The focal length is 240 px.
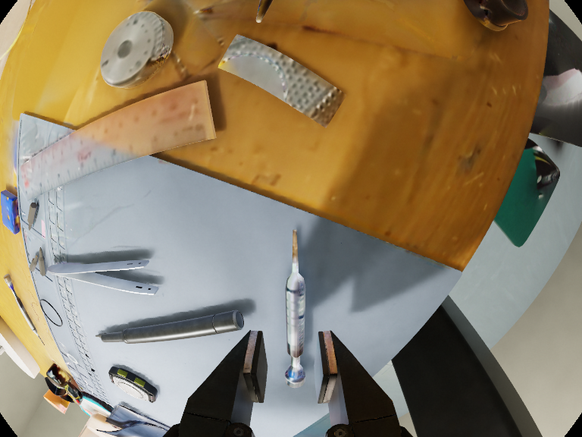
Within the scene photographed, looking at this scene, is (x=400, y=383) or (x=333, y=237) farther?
(x=400, y=383)

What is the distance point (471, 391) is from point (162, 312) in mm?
415

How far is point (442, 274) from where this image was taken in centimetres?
10.6

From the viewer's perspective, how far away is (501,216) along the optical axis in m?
0.447

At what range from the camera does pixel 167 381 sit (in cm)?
14.6

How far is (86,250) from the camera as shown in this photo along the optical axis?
10.3 cm

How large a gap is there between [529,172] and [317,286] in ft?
2.285

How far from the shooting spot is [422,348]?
0.364 meters

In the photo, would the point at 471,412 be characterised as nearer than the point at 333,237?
No

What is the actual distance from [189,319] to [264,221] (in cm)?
7.4

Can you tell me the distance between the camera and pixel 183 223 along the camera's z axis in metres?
0.096

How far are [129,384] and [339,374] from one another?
189 millimetres

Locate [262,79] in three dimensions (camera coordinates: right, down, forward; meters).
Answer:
(-0.010, -0.050, 0.076)

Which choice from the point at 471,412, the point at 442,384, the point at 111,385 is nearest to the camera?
the point at 111,385

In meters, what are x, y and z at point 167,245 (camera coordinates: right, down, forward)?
(-0.057, 0.012, 0.100)

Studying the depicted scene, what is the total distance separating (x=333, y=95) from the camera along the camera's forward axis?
7.9 cm

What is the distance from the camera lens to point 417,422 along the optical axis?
0.263 metres

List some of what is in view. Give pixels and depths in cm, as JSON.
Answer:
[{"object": "plastic ruler", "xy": [185, 108], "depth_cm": 7.7}, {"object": "watch component", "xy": [128, 388], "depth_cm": 13.9}, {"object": "tweezers", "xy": [98, 278], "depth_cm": 10.3}, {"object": "dark grey precision screwdriver", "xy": [229, 325], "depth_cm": 10.3}, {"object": "silver textured strip", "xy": [280, 70], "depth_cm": 7.5}, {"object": "round metal disc", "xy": [149, 37], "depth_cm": 6.2}]
